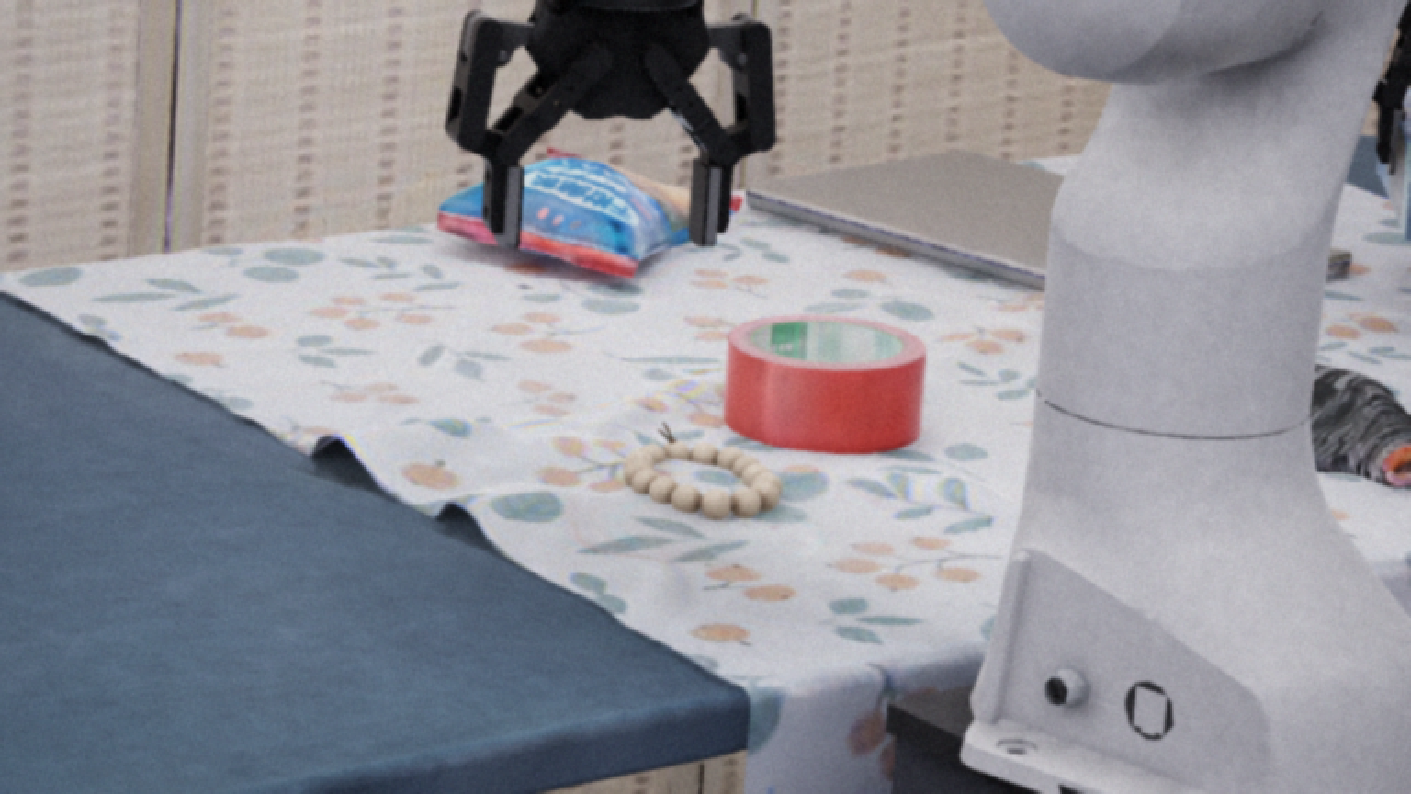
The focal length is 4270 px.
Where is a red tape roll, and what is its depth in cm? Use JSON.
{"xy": [858, 390], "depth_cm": 210.4}
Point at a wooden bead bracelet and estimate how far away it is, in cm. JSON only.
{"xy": [757, 500], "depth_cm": 200.0}
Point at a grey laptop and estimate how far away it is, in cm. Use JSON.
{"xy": [1004, 214], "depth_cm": 255.1}
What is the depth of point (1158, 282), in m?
1.648
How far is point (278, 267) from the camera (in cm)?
238.1
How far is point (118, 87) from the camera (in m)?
2.476
